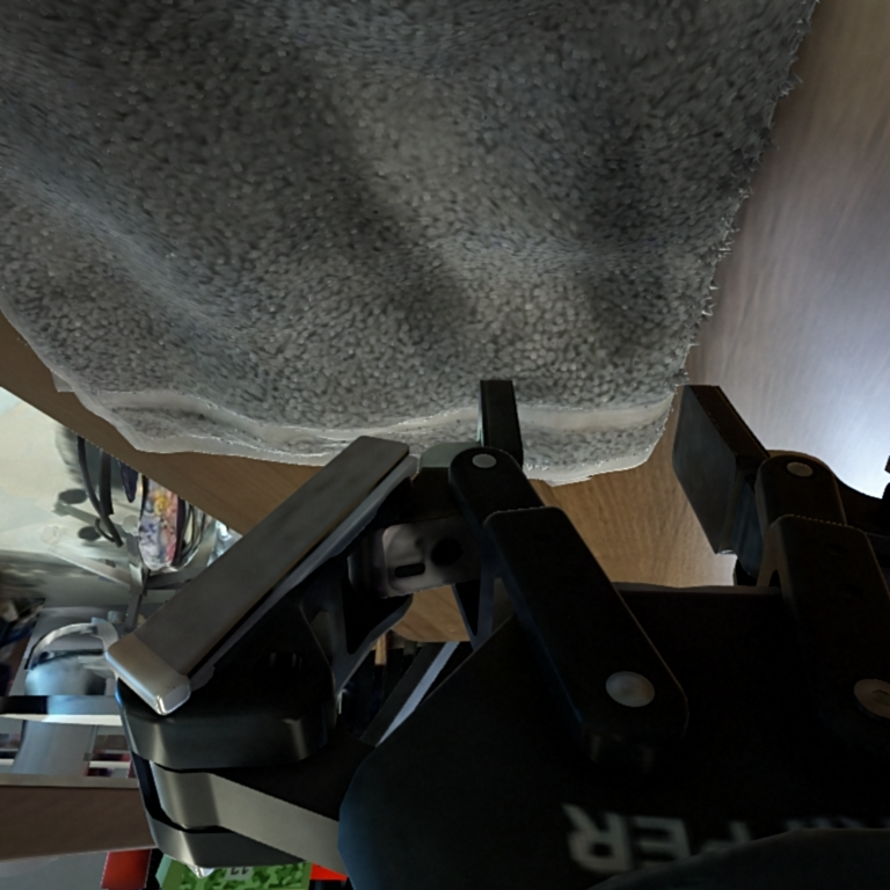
measured depth of pixel (816, 443) (cm):
25.4
pixel (870, 391) left-right relation to gripper:
right
lateral correction for pixel (872, 363):
right
pixel (872, 363) depth estimate (cm):
20.8
